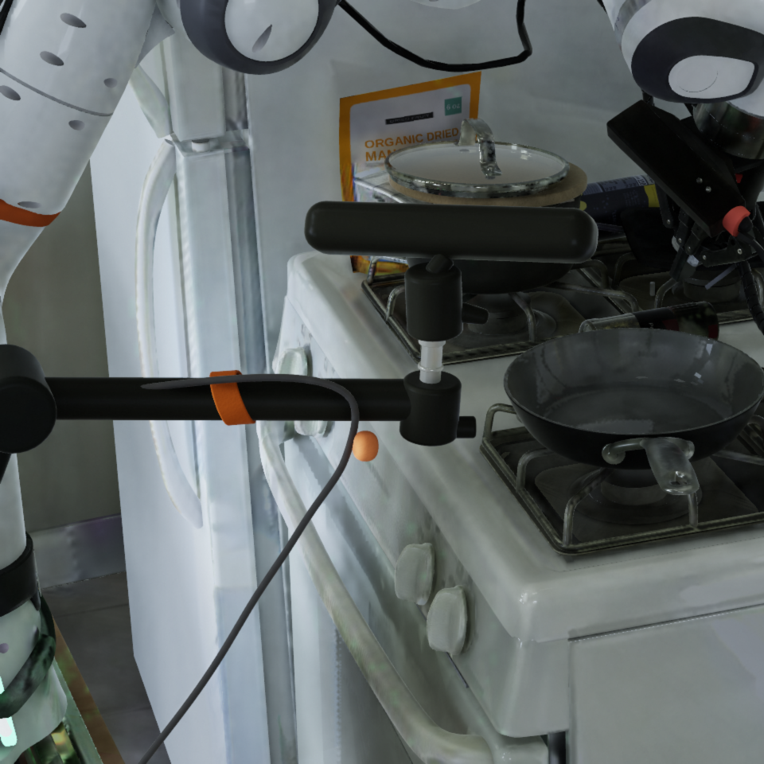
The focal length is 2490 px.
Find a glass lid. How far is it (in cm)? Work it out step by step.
Pixel: (466, 155)
Edges: (386, 157), (563, 157)
Span in the image = 563 - 386 = 177 px
True span ≈ 16.3 cm
Distance from the camera = focal length × true span / span in the image = 2490 × 16.3 / 177 = 229.3 cm
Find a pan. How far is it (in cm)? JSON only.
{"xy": [600, 375], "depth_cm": 205.0}
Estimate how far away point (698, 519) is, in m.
1.96
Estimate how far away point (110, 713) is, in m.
3.44
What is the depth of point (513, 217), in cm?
141.7
